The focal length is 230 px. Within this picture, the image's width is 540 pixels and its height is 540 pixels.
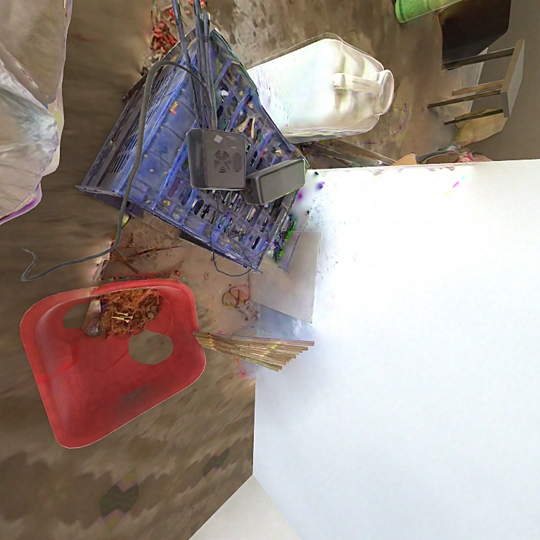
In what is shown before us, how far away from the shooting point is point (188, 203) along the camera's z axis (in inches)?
14.42

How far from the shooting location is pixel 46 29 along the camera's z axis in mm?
262

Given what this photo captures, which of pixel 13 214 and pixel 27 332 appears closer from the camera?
pixel 13 214

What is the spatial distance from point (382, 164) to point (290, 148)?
0.647m

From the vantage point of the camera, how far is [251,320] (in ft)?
3.936

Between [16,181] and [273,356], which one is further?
[273,356]

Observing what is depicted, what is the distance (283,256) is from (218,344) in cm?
41.6

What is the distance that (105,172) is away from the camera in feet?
1.327

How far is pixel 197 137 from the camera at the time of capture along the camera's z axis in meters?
0.307

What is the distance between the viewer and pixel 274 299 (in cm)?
103.7

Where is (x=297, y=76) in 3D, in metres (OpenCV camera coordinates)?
(0.078, -0.540, 0.640)

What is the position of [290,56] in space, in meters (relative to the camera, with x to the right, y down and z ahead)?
(0.058, -0.599, 0.642)

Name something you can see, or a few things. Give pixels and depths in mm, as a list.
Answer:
- red plastic basin [84,376]: 721 mm
- grey power adapter [215,170]: 328 mm

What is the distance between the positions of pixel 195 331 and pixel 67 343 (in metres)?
0.362

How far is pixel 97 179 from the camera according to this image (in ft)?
1.511

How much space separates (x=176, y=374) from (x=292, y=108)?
1.010 metres

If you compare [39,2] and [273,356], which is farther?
[273,356]

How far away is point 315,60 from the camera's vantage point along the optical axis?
1.959 ft
